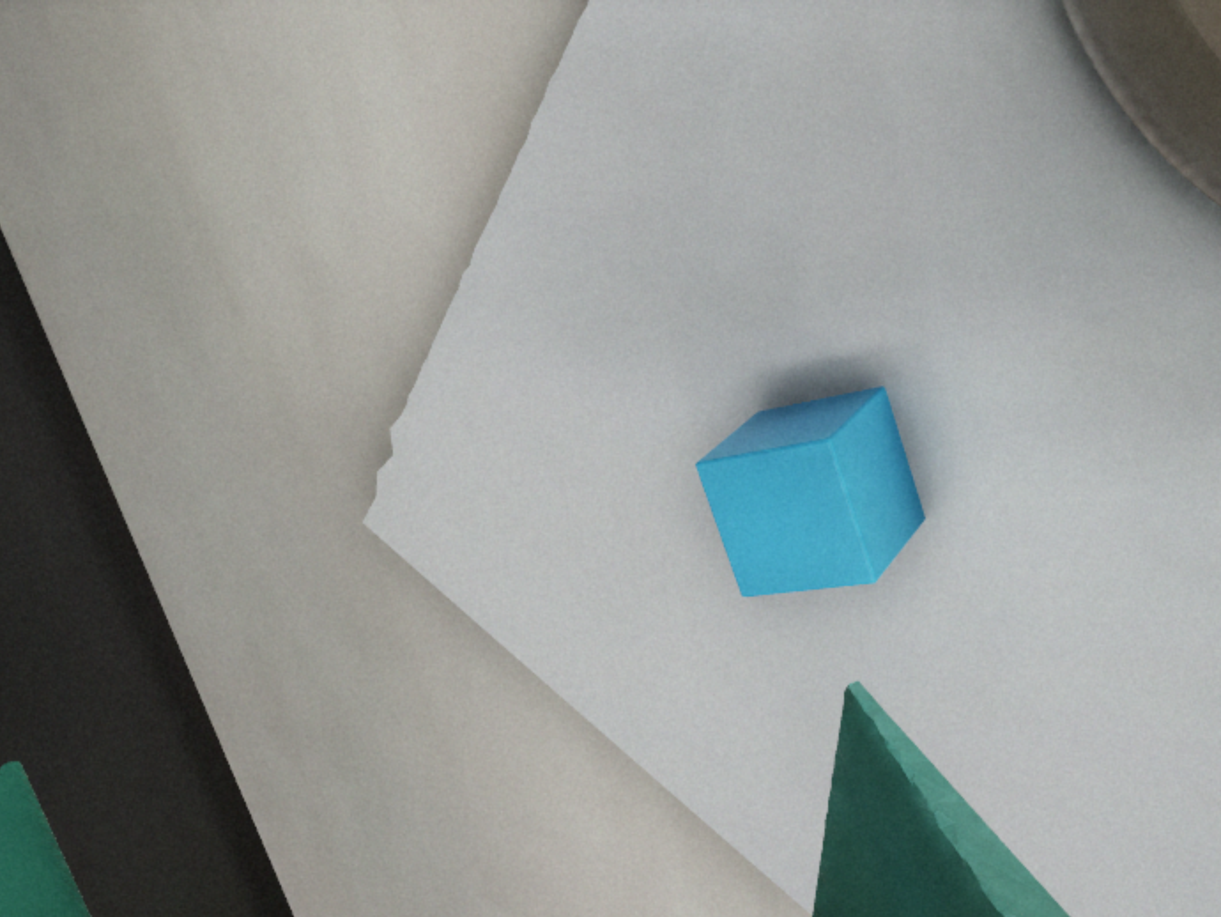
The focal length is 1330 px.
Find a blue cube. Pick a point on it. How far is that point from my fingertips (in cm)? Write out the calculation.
Where the fingertips would meet: at (640, 845), depth ~ 10.7 cm
Blue cube: at (836, 501), depth ~ 16.5 cm
Ahead = object depth - fingertip depth = 16.5 - 10.7 = 5.8 cm
Right of the fingertips ~ 2.7 cm
Down from the fingertips ~ -2.8 cm
Total distance = sqrt(ahead**2 + right**2 + down**2) = sqrt(5.8**2 + 2.7**2 + (-2.8)**2) = 7.0 cm
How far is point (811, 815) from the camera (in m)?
0.215
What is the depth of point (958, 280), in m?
0.166
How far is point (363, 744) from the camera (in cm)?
28.5
